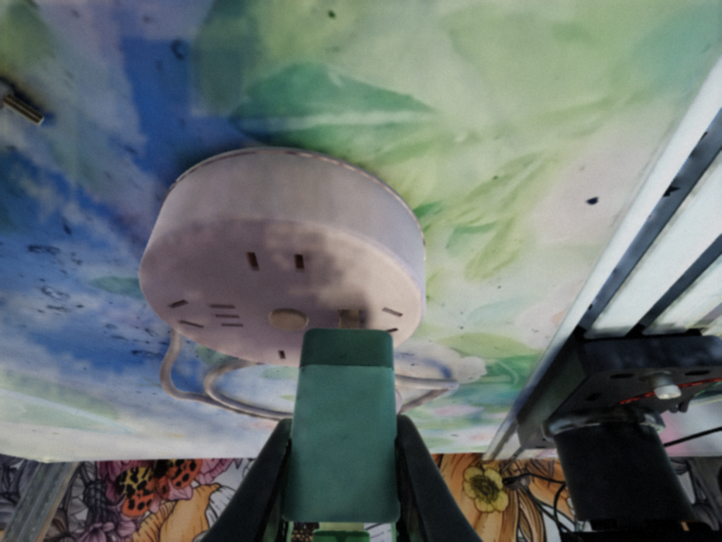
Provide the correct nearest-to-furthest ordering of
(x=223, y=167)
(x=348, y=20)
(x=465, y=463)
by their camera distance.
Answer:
1. (x=348, y=20)
2. (x=223, y=167)
3. (x=465, y=463)

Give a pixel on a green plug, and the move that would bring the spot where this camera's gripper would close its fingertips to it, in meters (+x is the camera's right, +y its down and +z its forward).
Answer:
(350, 430), offset (0.002, -0.008, -0.015)

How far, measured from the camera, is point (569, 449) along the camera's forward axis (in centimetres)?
22.8

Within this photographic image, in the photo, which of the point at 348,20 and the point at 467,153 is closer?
the point at 348,20

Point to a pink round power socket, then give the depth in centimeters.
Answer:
[249, 278], 10.1 centimeters

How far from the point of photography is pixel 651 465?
0.202 m

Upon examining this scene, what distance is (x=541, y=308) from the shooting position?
16.7cm

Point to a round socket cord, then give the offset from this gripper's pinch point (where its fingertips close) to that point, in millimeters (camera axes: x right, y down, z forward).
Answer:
(165, 366), offset (-106, 8, 97)

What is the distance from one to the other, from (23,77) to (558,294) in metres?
0.197

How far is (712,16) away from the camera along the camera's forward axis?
0.073 metres

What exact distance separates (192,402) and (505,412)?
27.7 centimetres

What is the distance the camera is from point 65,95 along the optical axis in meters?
0.088

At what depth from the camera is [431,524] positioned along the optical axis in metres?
0.059

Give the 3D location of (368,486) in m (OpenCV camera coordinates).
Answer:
(0.002, 0.047, 0.075)

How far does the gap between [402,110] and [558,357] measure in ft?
0.661

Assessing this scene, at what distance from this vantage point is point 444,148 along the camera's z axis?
0.098m

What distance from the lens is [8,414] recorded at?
0.337 m

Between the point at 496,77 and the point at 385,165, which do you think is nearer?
the point at 496,77

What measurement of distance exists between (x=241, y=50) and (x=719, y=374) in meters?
0.252

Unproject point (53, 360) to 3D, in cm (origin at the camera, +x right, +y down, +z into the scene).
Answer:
(-20.2, 5.9, 22.6)

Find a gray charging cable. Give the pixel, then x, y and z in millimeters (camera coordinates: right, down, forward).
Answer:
(5, 94), at (-84, -41, 81)
